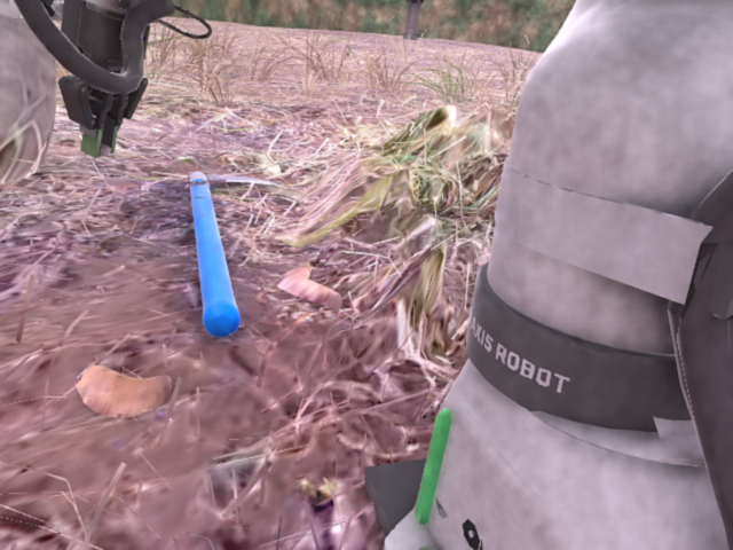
- Kindly provide the distance between the pale pink leaf located at (297, 279) and the curved orange-tan chunk located at (150, 386).
A) 81 millimeters
B) 129 millimeters
C) 51 millimeters
D) 207 millimeters
- D) 207 millimeters
- Which sits further from the lens, the pale pink leaf located at (297, 279) or the curved orange-tan chunk located at (150, 386)?
A) the pale pink leaf
B) the curved orange-tan chunk
- A) the pale pink leaf
- Need depth of the blue pole located at (207, 236) from the camera.
A) 608 millimeters
B) 951 millimeters
C) 389 millimeters
- A) 608 millimeters
